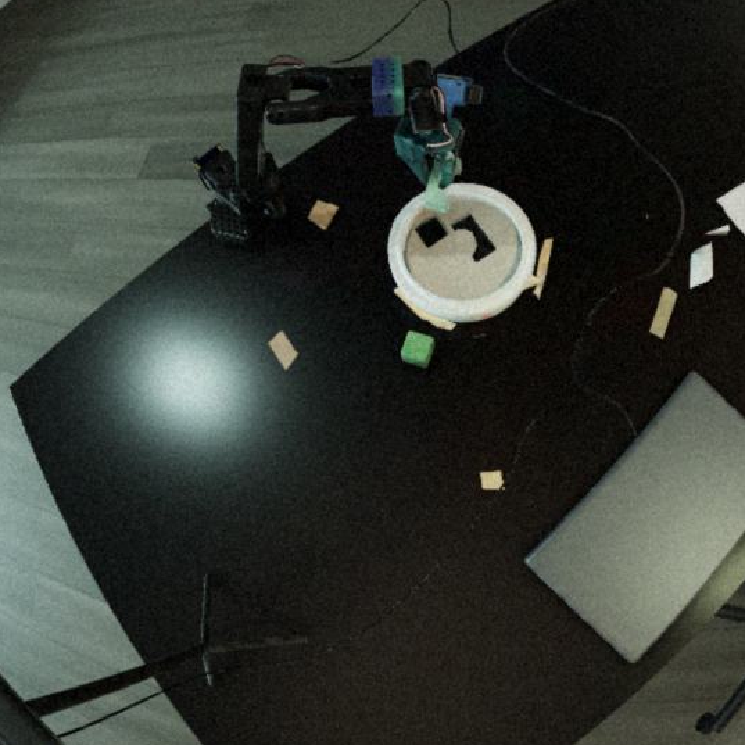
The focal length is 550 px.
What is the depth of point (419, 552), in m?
0.54
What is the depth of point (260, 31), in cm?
200.6
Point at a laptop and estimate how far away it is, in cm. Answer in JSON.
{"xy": [706, 471], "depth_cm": 52.1}
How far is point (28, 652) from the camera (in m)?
1.14
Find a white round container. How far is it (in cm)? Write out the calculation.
Pixel: (457, 260)
Opposite edges: (388, 252), (536, 252)
Span in pixels = 536 - 388 = 148 px
Real span: about 17.5 cm
Distance from the camera = focal length * real span / span in pixels = 550 * 17.5 / 148 = 65.0 cm
